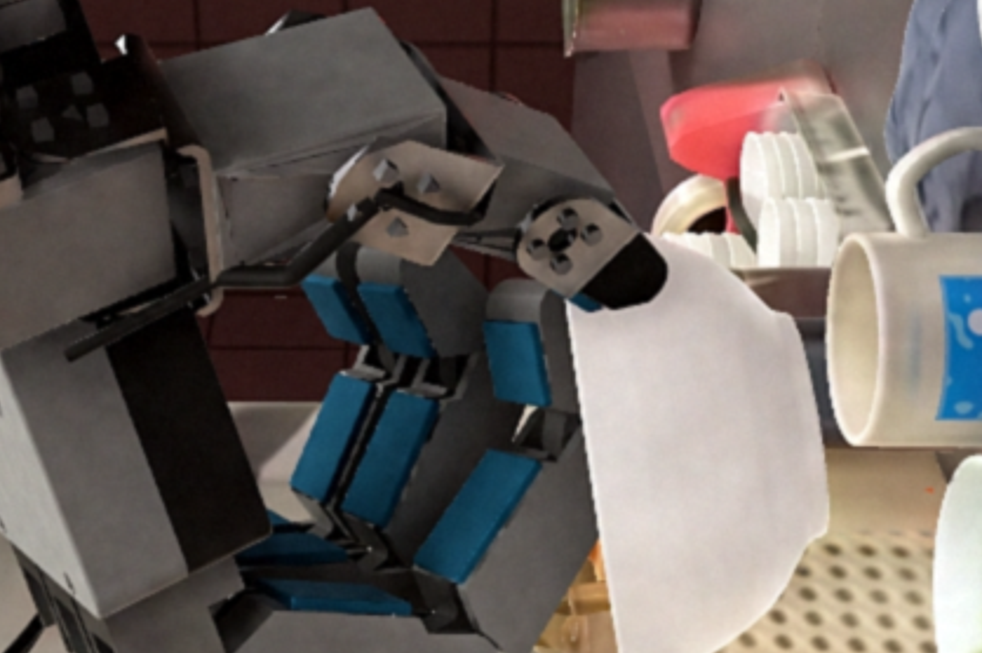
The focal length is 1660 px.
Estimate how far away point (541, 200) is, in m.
0.306
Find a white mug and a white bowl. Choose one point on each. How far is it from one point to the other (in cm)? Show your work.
White mug: pixel (898, 313), depth ≈ 59.2 cm
White bowl: pixel (696, 456), depth ≈ 33.2 cm
Gap across the image ≈ 12.7 cm
Depth gap = 59.2 − 33.2 = 26.0 cm
Straight-line distance = √(gap across the image² + depth gap²) = √(12.7² + 26.0²) = 28.9 cm
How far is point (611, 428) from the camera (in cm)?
32.9
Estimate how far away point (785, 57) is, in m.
1.155
